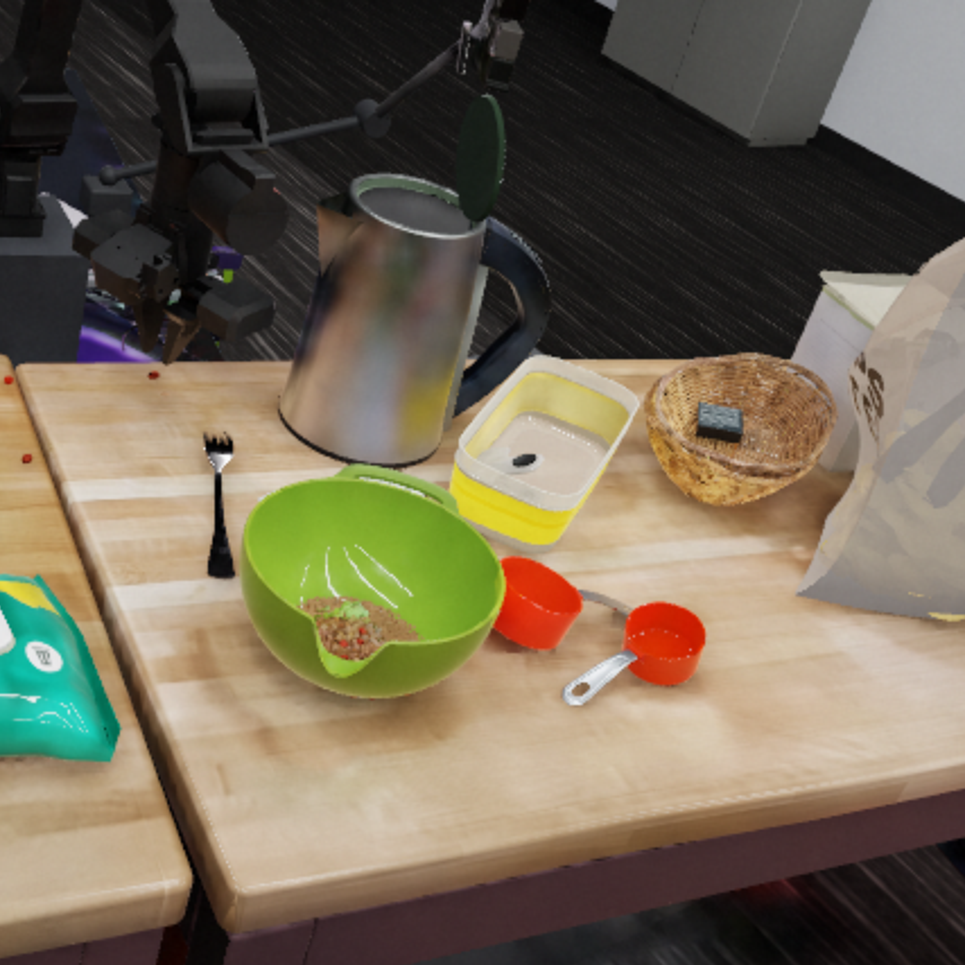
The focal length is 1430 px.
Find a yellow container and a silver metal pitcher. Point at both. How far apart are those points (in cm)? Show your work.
Yellow container: pixel (527, 514), depth ≈ 116.9 cm
Silver metal pitcher: pixel (423, 254), depth ≈ 115.0 cm
Gap in the image plane ≈ 22.7 cm
Depth gap = 116.9 − 115.0 = 1.9 cm
Straight-line distance = √(gap in the image plane² + depth gap²) = √(22.7² + 1.9²) = 22.8 cm
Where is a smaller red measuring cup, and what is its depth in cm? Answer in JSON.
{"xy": [676, 651], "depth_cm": 111.5}
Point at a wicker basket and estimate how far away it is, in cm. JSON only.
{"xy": [706, 489], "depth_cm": 129.0}
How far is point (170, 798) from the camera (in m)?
0.926
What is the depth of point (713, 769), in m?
1.031
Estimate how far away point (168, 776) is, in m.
0.927
